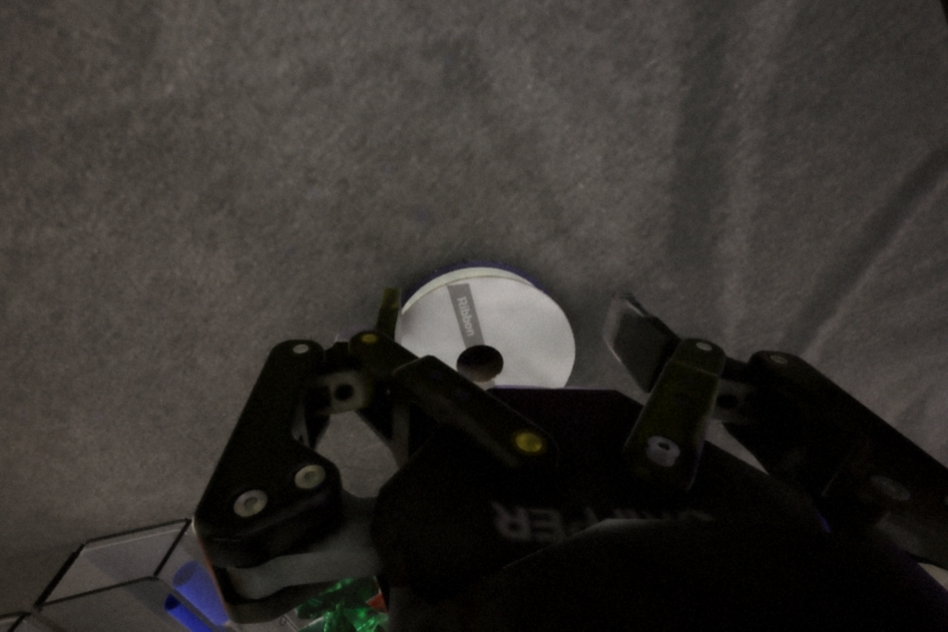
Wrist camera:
TCP lateral offset to the spot at pixel [740, 58] (centimeters; use signs: + is left):
-7.8
the spot at pixel [934, 368] distance from fingertips (centimeters):
24.3
forward gap from the fingertips along the gripper's axis to the spot at pixel [903, 52] (centimeters):
0.8
horizontal and vertical end effector correction for the spot at pixel [903, 52] (centimeters; count left and down as positive):
-13.7, -9.2
EE-frame vertical error the spot at pixel [740, 58] (centimeters; use signs: + is down):
-9.0
the spot at pixel [740, 58] forward separation from the gripper tips along the gripper's axis (centimeters):
0.5
